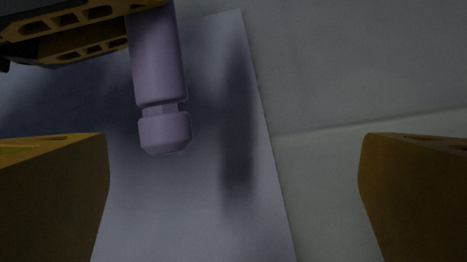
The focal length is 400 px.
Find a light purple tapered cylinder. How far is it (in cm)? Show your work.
Location: (145, 43)
Endpoints: (129, 52), (180, 44)
Apparent size = √((180 - 129)² + (52 - 44)²) = 52 px
Actual size ≈ 2.1 cm
Depth = focal length · actual size / apparent size = 400 · 2.1 / 52 = 16.2 cm
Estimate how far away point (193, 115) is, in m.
0.277
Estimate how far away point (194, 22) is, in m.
0.334
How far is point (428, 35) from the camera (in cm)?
27.1
